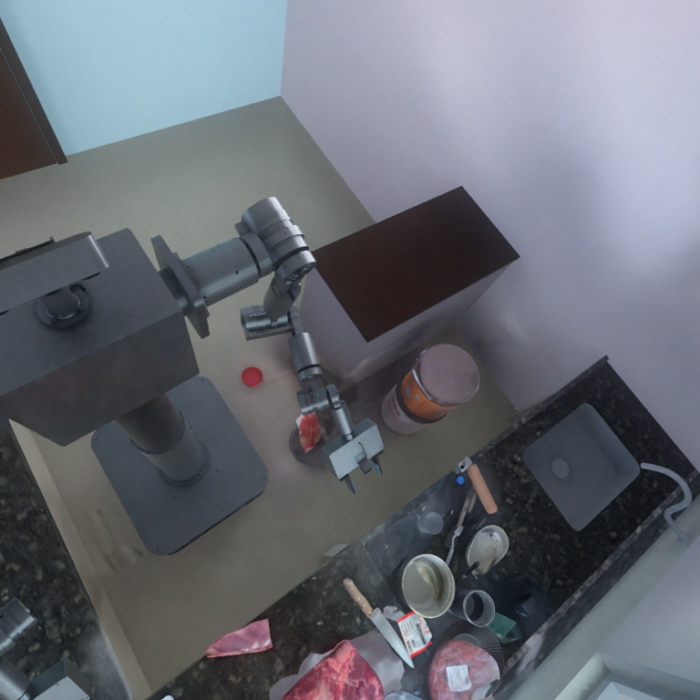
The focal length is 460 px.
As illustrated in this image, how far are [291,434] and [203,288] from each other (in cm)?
171.9

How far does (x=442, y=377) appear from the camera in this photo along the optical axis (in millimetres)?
2019

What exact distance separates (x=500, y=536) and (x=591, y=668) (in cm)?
43.5

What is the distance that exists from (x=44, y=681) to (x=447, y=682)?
3.590ft

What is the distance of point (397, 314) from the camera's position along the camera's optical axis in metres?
1.952

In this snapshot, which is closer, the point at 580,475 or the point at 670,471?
the point at 670,471

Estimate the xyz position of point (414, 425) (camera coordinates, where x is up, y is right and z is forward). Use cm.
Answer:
(-38.7, 33.1, 236.6)

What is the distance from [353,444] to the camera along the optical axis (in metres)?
1.179

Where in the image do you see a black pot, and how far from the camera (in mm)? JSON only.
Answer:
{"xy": [431, 578], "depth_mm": 1573}

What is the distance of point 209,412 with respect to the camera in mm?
2005

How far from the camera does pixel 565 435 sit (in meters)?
2.081

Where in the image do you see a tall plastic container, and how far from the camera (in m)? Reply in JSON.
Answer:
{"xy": [414, 395], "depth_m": 2.120}

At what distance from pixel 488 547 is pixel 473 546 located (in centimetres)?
5.6

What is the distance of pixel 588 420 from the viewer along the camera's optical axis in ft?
6.740

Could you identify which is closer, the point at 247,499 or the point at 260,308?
the point at 260,308

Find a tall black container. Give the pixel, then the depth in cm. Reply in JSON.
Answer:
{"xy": [473, 612], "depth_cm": 150.7}

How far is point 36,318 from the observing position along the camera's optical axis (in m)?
0.658

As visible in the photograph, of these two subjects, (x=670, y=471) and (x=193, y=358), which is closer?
(x=193, y=358)

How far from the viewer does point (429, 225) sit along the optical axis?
217.8cm

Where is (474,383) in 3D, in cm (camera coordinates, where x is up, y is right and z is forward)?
(-14.8, 55.3, 204.1)
